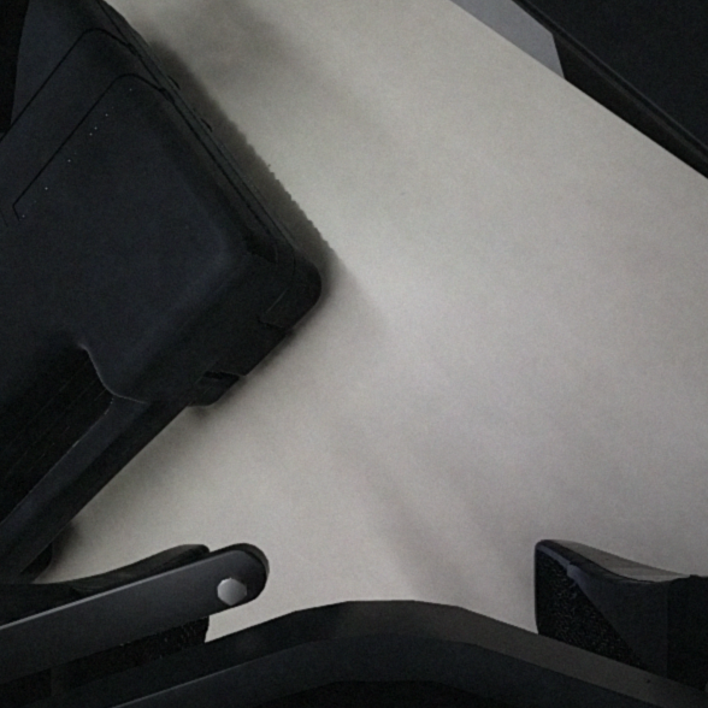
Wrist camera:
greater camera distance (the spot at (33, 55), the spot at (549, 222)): The spot at (33, 55)
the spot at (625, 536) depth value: 18.7 centimeters
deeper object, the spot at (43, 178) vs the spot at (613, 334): The spot at (43, 178)
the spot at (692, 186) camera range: 19.4 centimeters
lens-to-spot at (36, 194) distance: 26.1 centimeters
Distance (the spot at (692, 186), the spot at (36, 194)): 25.5 centimeters
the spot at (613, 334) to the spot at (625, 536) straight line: 6.4 centimeters
